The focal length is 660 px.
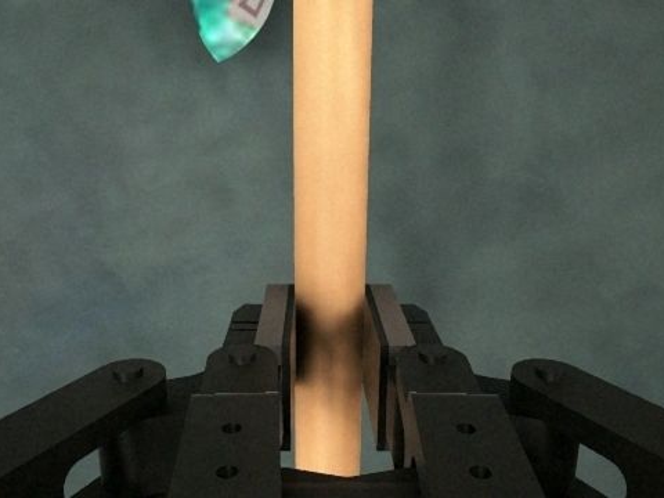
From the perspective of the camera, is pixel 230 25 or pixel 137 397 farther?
pixel 230 25

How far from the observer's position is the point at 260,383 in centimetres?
10.4

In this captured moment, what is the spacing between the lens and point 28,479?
83 millimetres

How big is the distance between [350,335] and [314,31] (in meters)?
0.064

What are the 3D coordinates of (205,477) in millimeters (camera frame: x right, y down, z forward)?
(-14, 25, 72)

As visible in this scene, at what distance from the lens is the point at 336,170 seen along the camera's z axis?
0.133 m

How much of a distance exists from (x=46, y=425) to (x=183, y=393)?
0.080 feet

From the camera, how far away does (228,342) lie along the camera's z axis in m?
0.130

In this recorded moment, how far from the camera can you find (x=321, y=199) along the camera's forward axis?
13.4 cm

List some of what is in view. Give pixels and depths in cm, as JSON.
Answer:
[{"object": "wooden drumstick", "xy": [336, 168], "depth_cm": 13.2}]

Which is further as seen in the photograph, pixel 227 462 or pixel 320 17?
pixel 320 17

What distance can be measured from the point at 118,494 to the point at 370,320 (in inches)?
2.30

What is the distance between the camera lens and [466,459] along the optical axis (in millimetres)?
77

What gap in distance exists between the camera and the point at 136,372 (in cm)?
10.4

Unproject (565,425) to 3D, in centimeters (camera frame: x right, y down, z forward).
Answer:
(3.5, 2.6, 10.0)

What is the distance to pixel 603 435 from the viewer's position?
0.308 ft

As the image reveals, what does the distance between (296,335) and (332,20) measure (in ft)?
0.221

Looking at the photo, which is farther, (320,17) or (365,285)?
(365,285)
